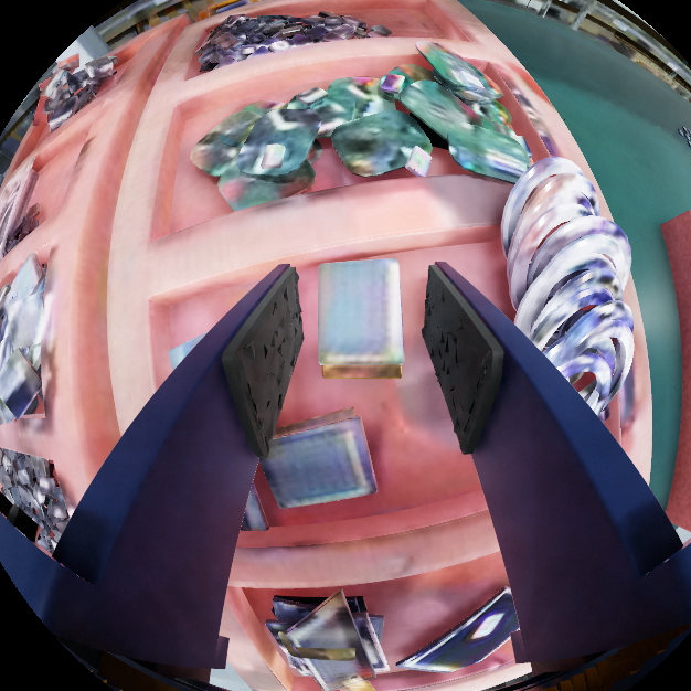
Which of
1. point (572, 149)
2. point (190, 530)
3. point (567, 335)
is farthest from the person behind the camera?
point (572, 149)

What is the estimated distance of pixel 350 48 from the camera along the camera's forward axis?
96 millimetres

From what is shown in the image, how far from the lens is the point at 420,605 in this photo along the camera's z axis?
0.088 m

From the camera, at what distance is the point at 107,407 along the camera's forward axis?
4.23 inches

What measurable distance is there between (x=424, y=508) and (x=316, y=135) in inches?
5.67

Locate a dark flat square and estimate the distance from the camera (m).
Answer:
(434,657), 0.075 m

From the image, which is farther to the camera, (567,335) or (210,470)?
(567,335)

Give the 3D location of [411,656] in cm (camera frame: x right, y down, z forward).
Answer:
(2.5, 13.8, 7.5)

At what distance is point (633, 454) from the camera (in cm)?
7.3

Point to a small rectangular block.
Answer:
(350,298)

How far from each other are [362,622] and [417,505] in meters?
0.056

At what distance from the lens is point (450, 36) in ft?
0.354

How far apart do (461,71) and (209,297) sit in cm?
15.0

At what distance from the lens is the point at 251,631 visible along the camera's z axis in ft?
0.268

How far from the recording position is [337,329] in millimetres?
95

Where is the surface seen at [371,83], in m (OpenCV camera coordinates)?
(0.009, -0.124, 0.100)

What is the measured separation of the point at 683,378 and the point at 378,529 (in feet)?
0.709

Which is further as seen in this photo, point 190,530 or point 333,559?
point 333,559

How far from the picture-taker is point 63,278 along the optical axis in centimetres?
9.1
